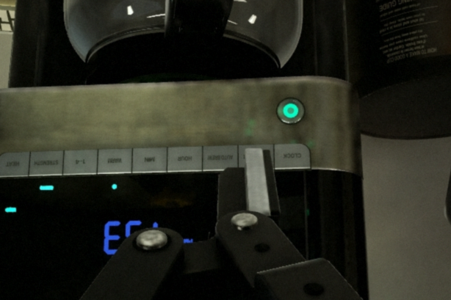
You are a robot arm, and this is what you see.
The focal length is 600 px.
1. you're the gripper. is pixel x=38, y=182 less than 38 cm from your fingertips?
yep
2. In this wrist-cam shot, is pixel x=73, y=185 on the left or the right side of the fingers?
Pixel x=73, y=185? left.
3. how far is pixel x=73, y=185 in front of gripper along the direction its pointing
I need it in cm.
It's 9.4 cm.
